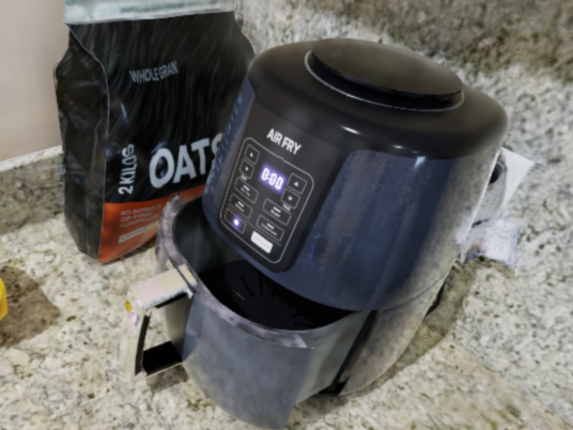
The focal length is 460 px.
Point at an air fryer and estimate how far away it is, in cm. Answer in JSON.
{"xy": [360, 135], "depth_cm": 33.9}
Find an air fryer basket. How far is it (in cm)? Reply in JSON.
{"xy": [277, 381], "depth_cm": 40.2}
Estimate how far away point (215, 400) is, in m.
0.47
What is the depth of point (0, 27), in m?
0.53
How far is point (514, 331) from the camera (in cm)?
56.9
